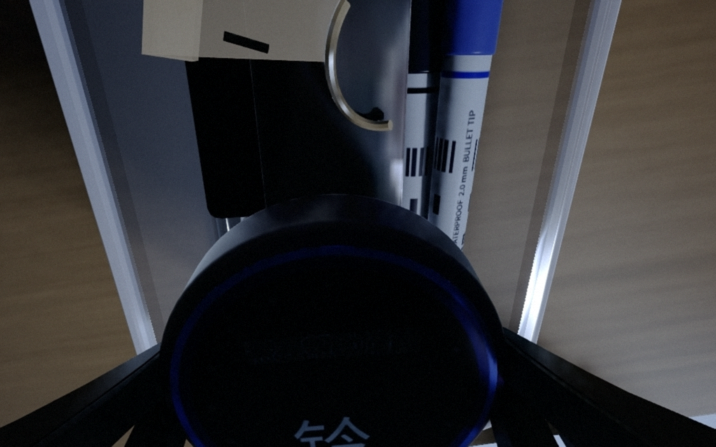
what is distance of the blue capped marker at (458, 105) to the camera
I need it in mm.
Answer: 121
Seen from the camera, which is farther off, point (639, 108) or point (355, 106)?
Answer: point (639, 108)
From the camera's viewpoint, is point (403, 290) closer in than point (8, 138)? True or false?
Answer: true
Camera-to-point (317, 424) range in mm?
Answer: 82
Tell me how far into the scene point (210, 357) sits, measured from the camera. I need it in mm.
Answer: 73
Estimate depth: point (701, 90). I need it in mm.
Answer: 152
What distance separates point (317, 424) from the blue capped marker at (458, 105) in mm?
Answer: 103
